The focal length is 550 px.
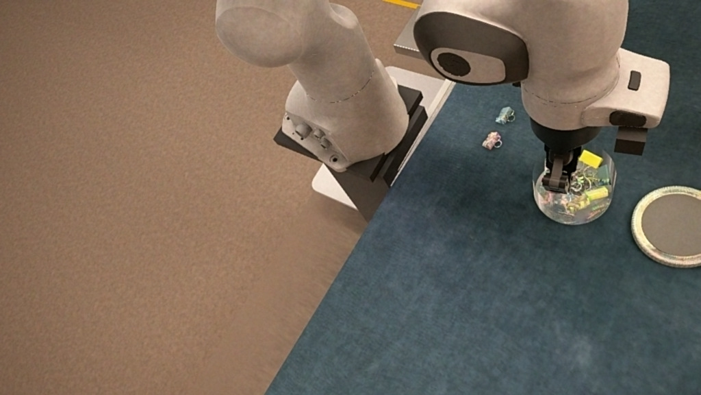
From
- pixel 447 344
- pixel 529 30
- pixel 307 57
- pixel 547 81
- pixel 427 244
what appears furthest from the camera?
pixel 427 244

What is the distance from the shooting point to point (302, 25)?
569 millimetres

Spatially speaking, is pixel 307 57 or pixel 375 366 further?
pixel 375 366

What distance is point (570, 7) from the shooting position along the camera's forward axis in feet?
1.34

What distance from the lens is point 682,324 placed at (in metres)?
0.64

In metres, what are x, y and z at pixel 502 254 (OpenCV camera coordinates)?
(0.206, 0.077, 0.749)

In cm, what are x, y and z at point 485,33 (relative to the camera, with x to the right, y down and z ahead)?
(11.2, -13.7, 46.0)

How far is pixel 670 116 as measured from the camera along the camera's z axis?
758 mm

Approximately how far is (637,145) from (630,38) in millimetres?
395

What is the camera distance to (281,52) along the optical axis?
1.881 feet

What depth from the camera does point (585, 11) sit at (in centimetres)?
41.1

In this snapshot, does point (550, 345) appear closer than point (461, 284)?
Yes

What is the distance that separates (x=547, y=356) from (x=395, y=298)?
209 mm

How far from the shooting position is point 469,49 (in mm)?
468

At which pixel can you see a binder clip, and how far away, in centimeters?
(602, 192), 69.8 centimeters

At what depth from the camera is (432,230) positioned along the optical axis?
2.615ft

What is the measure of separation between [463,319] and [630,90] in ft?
1.17

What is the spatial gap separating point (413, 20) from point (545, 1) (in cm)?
65.7
